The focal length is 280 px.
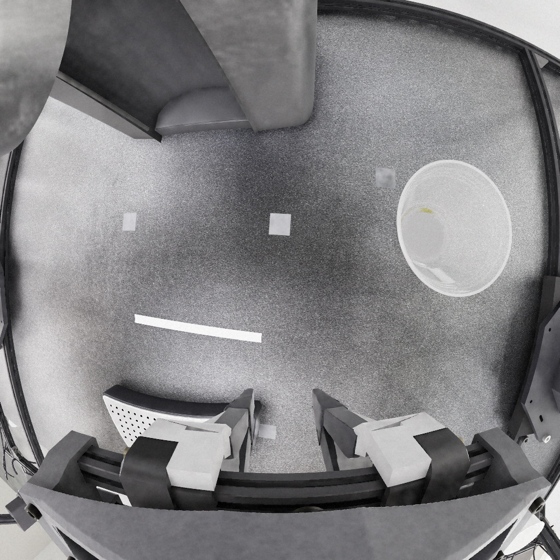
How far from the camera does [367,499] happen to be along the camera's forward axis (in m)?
0.06

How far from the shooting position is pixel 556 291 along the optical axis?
0.18 m

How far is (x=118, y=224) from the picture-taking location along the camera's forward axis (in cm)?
28.0

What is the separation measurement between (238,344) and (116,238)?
0.19 m

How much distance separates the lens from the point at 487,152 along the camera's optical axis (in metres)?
0.21

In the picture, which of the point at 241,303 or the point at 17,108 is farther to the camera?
the point at 241,303

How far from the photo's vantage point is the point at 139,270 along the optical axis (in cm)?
28.0

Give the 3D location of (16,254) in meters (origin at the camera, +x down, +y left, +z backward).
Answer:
(-0.043, 0.448, -0.320)

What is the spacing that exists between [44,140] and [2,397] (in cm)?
57.4

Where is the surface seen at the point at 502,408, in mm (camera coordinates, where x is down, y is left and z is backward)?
(153, -265, -231)

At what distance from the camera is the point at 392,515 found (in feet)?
0.12

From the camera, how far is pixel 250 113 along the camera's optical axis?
211 millimetres

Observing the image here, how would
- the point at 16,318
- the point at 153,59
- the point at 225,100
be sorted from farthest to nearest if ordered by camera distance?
the point at 16,318 > the point at 225,100 > the point at 153,59

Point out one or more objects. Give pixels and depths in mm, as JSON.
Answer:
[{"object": "clear plastic cup", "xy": [471, 233], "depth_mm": 198}]

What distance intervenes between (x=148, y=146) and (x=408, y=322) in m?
0.34

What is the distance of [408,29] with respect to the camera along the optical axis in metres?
0.21

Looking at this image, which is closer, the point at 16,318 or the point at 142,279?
the point at 142,279

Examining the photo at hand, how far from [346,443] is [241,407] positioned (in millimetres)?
54
